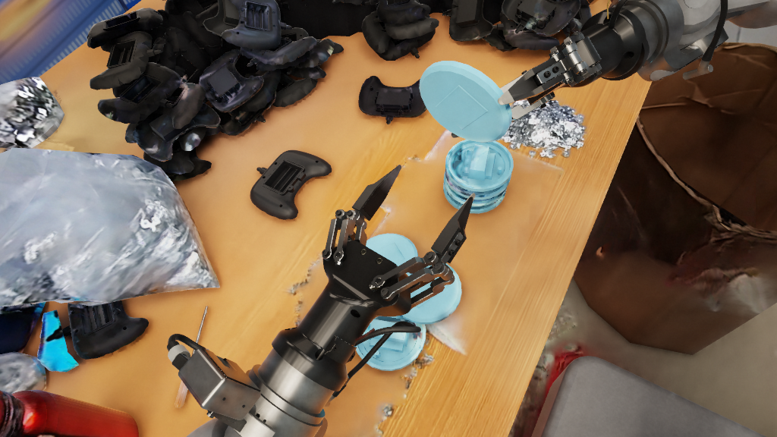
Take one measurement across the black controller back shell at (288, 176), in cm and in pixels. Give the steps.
Real size ≈ 11.5 cm
Edge pixels: (262, 210), (307, 153)
Apparent size = √((307 − 262)² + (210 − 153)²) = 73 px
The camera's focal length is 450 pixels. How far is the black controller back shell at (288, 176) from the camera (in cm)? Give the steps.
Depth = focal length × real size / apparent size = 450 × 11.5 / 73 = 70.9 cm
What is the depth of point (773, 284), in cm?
83.8
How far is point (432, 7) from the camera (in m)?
0.878
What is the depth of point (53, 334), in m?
0.577
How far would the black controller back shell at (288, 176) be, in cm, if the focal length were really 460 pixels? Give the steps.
Depth = focal length × real size / apparent size = 460 × 11.5 / 73 = 72.5 cm
